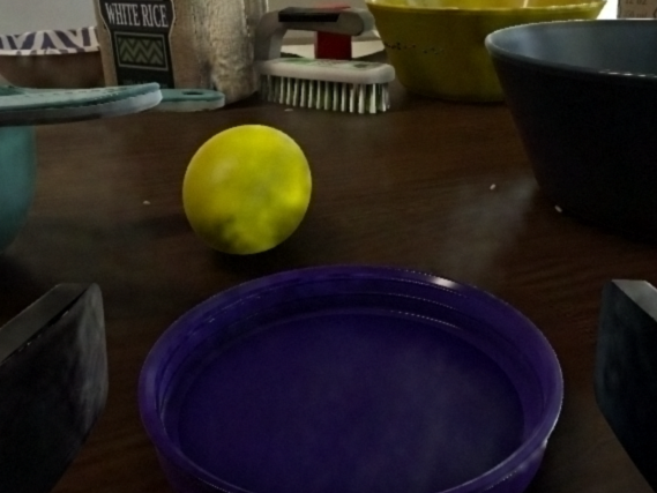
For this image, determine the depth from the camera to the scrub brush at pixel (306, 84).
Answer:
46.0 centimeters
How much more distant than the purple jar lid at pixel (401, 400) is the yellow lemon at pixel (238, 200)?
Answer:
5.2 centimeters
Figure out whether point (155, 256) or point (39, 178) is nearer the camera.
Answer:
Point (155, 256)
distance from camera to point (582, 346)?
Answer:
18.0 centimeters
